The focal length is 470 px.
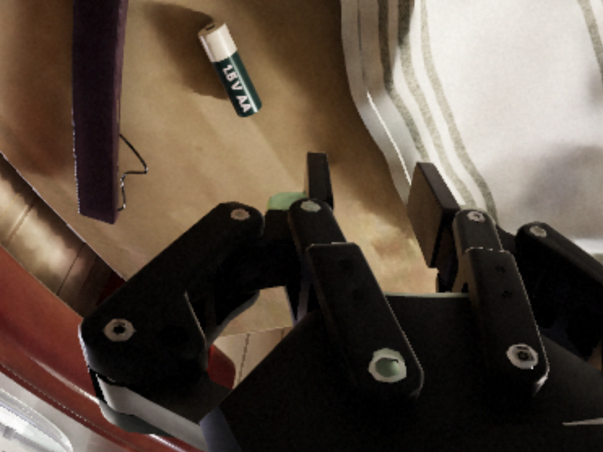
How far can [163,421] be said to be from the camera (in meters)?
0.080

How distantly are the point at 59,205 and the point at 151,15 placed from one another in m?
0.179

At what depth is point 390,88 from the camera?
0.637 feet

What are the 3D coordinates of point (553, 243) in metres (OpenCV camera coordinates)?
(0.069, 0.006, 0.118)

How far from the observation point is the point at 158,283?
93 millimetres

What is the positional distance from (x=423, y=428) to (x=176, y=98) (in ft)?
0.725

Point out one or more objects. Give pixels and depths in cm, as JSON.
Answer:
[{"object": "battery", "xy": [221, 49], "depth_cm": 20.8}]

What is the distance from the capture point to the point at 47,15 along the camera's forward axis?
214 mm

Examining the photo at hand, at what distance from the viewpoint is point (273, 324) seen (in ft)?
1.307

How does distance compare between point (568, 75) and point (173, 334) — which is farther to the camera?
point (568, 75)

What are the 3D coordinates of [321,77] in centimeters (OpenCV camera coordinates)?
(1.0, -7.4, 22.8)

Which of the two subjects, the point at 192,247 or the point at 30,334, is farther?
the point at 30,334

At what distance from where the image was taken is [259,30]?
213mm

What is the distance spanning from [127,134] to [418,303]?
0.224 meters

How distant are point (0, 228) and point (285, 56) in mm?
278

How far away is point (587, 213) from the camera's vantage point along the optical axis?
0.778 ft

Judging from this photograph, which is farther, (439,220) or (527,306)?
(439,220)

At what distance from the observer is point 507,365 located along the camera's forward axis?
7.5 centimetres
